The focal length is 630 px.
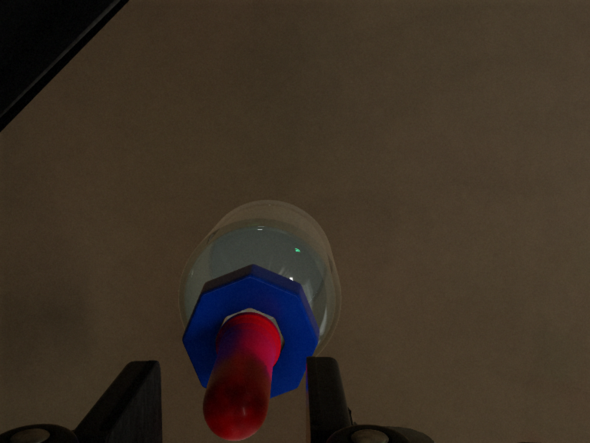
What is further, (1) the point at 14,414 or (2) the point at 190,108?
(1) the point at 14,414

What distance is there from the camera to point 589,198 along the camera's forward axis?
264 mm

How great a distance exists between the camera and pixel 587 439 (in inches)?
11.02

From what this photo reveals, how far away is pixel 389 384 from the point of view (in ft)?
0.918

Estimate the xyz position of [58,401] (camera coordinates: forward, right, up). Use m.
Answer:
(0.288, -0.108, -0.082)

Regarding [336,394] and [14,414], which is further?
[14,414]

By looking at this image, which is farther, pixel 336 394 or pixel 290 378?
pixel 290 378

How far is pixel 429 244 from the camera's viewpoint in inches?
10.62

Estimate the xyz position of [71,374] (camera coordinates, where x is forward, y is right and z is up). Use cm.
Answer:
(28.5, -10.1, -6.9)

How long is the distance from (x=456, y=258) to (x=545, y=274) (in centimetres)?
3.9

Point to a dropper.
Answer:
(247,408)

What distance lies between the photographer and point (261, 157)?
0.267 metres

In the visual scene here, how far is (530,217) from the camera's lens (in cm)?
26.6

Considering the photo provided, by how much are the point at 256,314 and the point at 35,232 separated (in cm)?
15.2

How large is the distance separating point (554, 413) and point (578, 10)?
171 millimetres

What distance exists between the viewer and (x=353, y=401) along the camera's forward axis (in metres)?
0.282

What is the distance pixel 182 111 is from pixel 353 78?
73 mm

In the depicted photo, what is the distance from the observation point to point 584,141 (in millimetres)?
261
